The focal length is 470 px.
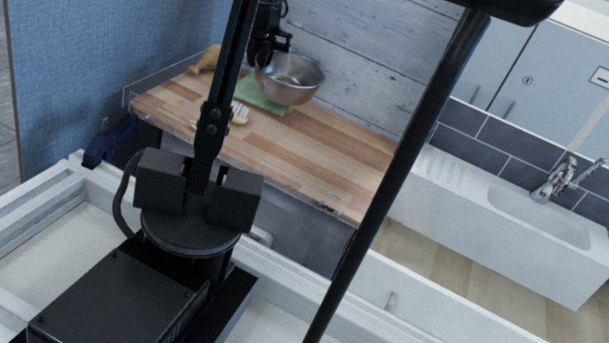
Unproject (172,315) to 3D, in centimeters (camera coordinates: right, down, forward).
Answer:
(-10.8, 11.8, 38.9)

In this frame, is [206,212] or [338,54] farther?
[338,54]

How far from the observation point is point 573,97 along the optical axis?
118.3cm

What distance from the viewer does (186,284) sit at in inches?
16.56

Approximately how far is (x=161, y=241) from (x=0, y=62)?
1501mm

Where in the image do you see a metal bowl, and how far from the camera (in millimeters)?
(286,77), 807 millimeters

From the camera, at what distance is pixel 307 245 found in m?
0.71

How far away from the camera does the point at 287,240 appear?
2.379ft

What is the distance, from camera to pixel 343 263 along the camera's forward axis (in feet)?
1.20

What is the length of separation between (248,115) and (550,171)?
49.4 centimetres

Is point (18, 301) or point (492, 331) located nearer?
point (18, 301)

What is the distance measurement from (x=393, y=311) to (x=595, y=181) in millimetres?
377

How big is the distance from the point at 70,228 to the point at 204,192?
237 millimetres

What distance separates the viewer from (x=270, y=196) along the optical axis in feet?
2.28

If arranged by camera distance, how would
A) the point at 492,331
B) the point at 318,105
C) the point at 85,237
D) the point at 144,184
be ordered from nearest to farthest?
the point at 144,184 → the point at 85,237 → the point at 492,331 → the point at 318,105

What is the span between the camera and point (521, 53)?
1.18 meters

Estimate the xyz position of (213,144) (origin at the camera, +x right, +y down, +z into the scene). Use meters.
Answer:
(-0.078, -0.023, 0.406)

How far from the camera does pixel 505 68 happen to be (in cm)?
121.3
